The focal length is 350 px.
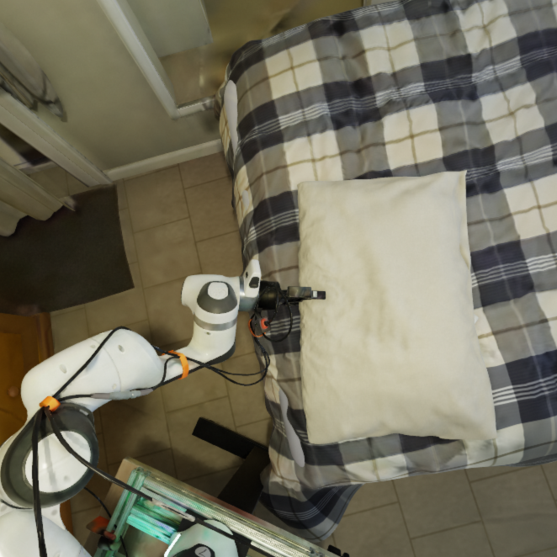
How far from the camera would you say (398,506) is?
56.53 inches

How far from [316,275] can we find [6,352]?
4.608ft

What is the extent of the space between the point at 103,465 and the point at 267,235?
1.378 meters

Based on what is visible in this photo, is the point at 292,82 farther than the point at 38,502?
Yes

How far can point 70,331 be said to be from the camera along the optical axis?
1.800m

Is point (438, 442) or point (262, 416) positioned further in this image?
point (262, 416)

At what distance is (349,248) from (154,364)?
540 millimetres

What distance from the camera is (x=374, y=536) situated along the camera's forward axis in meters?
1.423

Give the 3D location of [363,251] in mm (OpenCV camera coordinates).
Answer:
(222, -70, 893)

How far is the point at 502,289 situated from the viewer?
3.023ft

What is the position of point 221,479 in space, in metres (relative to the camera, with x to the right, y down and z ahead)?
(-0.250, 0.897, 1.553)

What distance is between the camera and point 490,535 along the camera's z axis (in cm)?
136.8

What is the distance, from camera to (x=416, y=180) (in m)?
0.928

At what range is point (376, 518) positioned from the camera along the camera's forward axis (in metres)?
1.437

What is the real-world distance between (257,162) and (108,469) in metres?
1.521

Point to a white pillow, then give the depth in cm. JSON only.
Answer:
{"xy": [405, 355], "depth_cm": 82.3}

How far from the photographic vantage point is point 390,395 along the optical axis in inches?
32.54

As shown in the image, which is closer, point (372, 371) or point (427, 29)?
point (372, 371)
